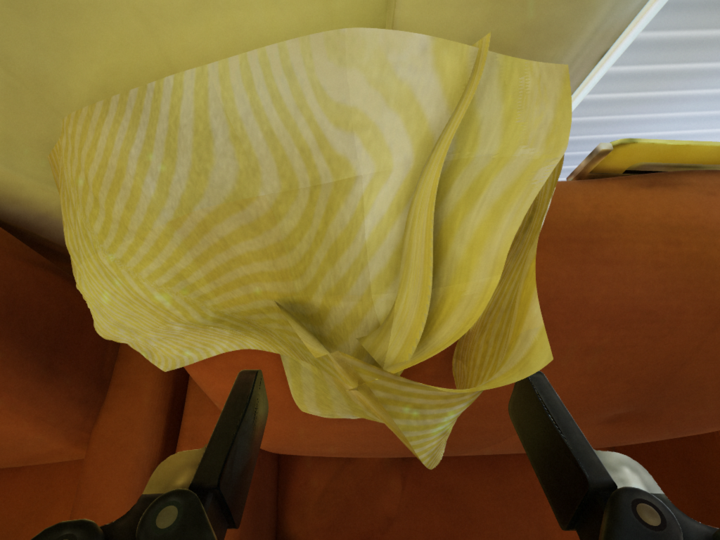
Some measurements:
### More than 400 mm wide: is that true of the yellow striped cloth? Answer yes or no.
No

